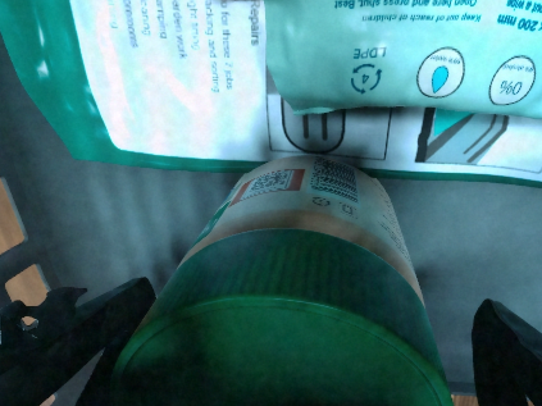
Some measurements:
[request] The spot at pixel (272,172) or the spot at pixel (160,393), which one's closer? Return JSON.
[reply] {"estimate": "spot at pixel (160,393)"}
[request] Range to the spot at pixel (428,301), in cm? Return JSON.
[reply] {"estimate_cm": 14.6}
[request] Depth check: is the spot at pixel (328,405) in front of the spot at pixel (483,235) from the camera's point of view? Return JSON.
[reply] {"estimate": true}
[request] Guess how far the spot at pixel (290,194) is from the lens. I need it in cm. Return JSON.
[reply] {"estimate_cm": 8.5}
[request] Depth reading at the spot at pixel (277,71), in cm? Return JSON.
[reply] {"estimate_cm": 9.4}
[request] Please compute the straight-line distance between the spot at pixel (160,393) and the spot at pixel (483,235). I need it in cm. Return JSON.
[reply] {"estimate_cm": 12.3}
